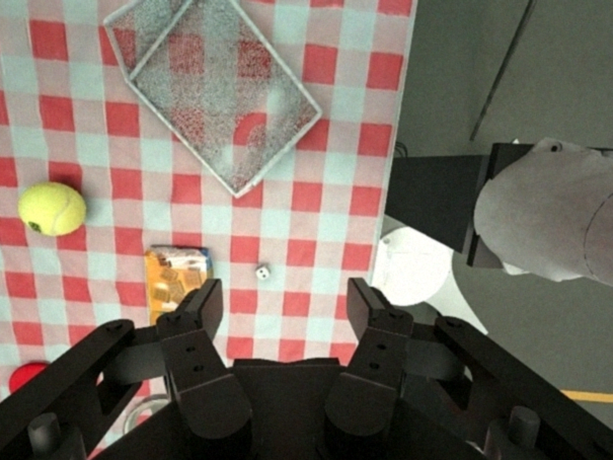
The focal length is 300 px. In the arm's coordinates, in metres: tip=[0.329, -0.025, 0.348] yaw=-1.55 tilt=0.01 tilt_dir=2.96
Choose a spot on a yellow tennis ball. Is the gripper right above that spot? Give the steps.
Yellow tennis ball: pixel (34, 207)
Going straight down, the gripper lands at: (284, 211)
Error right in the image ~ -0.285 m
Error up in the image ~ 0.017 m
Image right, in the arm's axes = (cos(yaw), sin(yaw)) = (cos(-1.55), sin(-1.55)) = (0.021, -1.000)
Image up, in the arm's axes = (-sin(yaw), cos(yaw)) = (1.000, 0.021)
Move = error right * image right + error up * image up = -0.285 * (0.021, -1.000) + 0.017 * (1.000, 0.021) = (0.011, 0.285) m
New position = tip + move = (0.329, -0.025) + (0.011, 0.285) = (0.340, 0.260) m
Distance to move = sqrt(0.011**2 + 0.285**2) = 0.285 m
Lined up (within 0.02 m)? 0.285 >= 0.02, so no
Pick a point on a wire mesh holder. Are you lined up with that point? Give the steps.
Wire mesh holder: pixel (135, 4)
Going straight down, the gripper lands at: (284, 211)
Error right in the image ~ -0.140 m
Error up in the image ~ 0.209 m
Image right, in the arm's axes = (cos(yaw), sin(yaw)) = (cos(-1.55), sin(-1.55)) = (0.021, -1.000)
Image up, in the arm's axes = (-sin(yaw), cos(yaw)) = (1.000, 0.021)
Move = error right * image right + error up * image up = -0.140 * (0.021, -1.000) + 0.209 * (1.000, 0.021) = (0.206, 0.144) m
New position = tip + move = (0.329, -0.025) + (0.206, 0.144) = (0.535, 0.119) m
Distance to move = sqrt(0.206**2 + 0.144**2) = 0.251 m
Lined up (within 0.02 m)? 0.251 >= 0.02, so no
